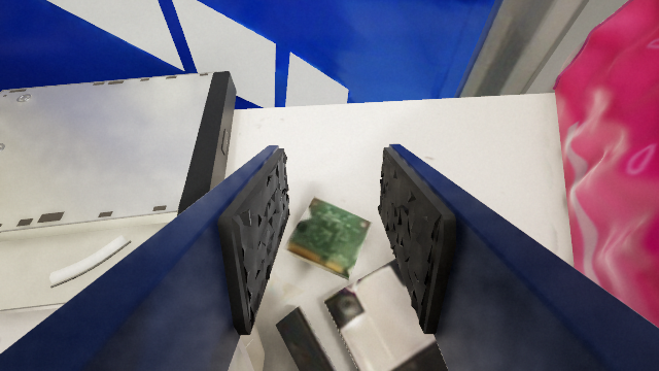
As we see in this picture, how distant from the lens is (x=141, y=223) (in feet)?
0.350

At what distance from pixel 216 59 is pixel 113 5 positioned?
0.056m

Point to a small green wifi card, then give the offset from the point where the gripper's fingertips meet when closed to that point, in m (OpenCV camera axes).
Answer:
(320, 223), offset (-0.005, 0.017, 0.016)

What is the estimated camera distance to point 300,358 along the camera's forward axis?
0.080m

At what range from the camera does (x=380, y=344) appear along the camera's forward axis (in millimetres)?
83

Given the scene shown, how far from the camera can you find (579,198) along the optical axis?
4.09 inches

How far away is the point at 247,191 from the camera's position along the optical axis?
0.051 metres

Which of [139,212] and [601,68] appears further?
[601,68]

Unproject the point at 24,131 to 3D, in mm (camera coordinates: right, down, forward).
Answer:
(-155, -27, 132)

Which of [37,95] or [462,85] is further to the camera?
[462,85]

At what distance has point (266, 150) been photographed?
0.080 m

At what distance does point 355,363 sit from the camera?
81mm

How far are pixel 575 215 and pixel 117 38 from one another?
260 millimetres

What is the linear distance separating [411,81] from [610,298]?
7.77 inches

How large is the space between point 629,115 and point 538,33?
0.099m

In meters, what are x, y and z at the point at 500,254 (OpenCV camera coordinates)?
(0.020, 0.008, 0.030)

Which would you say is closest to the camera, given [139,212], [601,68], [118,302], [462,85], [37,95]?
[118,302]

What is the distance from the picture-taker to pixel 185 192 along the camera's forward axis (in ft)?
0.352
